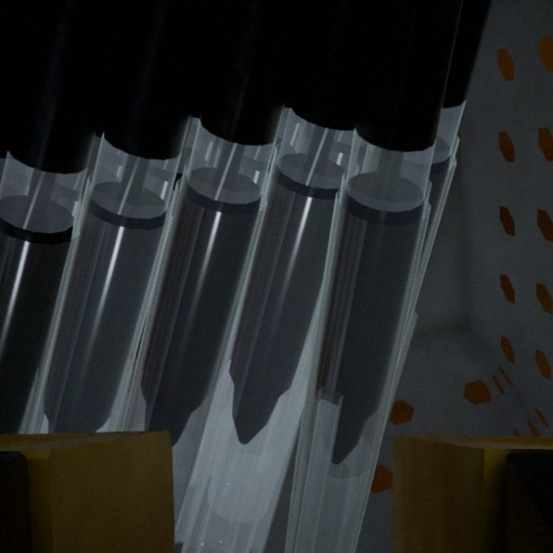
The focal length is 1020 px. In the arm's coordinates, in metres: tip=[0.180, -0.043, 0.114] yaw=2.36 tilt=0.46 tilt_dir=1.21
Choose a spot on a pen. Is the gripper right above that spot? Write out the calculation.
Pen: pixel (70, 17)
Spot straight below the gripper: (243, 341)
Error right in the image ≈ -0.018 m
Error up in the image ≈ 0.047 m
Image right, in the arm's axes = (cos(yaw), sin(yaw)) = (cos(2.36), sin(2.36)) = (-0.710, 0.704)
Image up, in the arm's axes = (-sin(yaw), cos(yaw)) = (-0.704, -0.710)
Move = error right * image right + error up * image up = -0.018 * (-0.710, 0.704) + 0.047 * (-0.704, -0.710) = (-0.020, -0.046) m
Goal = tip + move = (0.180, -0.043) + (-0.020, -0.046) = (0.160, -0.089) m
Length of the move = sqrt((-0.020)^2 + (-0.046)^2) = 0.050 m
Lined up (within 0.02 m)? 0.050 >= 0.02, so no
